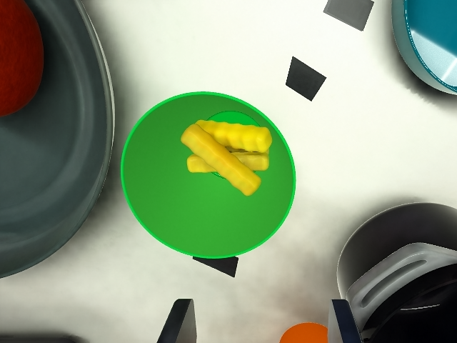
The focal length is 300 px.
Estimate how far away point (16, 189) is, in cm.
21.5
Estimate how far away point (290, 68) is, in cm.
19.6
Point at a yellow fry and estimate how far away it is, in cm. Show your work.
Location: (204, 139)
Endpoints: (185, 129), (256, 190)
Size in the image = sqrt((256 - 185)**2 + (190 - 129)**2) = 94 px
True size ~ 5.2 cm
Distance from the camera = focal length * true size / size in the image = 300 * 5.2 / 94 = 16.6 cm
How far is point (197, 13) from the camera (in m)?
0.187
